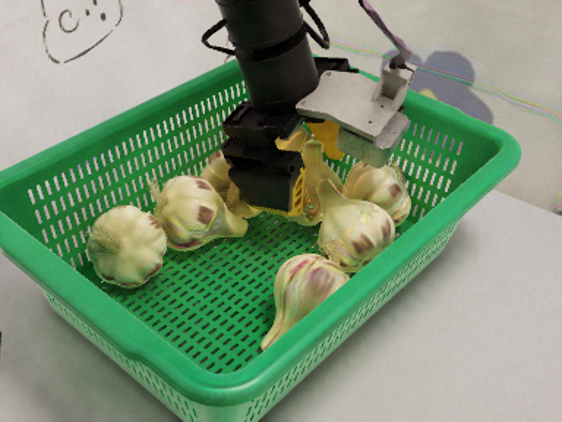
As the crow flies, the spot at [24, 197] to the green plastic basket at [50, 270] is eleven centimetres.
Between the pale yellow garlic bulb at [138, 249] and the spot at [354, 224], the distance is seventeen centimetres.
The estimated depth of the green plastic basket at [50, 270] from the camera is forty-four centimetres.
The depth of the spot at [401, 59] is fifty centimetres.
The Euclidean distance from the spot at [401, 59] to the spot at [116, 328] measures twenty-six centimetres.
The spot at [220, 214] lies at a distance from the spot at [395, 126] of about sixteen centimetres.
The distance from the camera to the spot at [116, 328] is forty centimetres.
